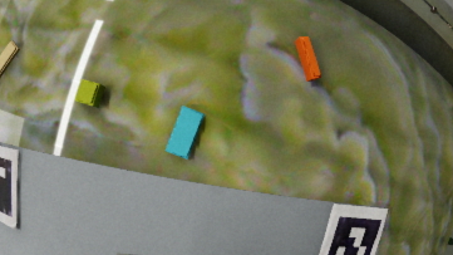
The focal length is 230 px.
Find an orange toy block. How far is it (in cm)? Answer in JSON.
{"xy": [304, 53], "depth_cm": 14.2}
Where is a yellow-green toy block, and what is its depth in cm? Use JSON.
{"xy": [85, 91], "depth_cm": 14.3}
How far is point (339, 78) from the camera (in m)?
0.15
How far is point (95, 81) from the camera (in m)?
0.15
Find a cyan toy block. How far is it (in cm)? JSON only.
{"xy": [186, 119], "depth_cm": 14.9}
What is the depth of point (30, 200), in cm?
15.9
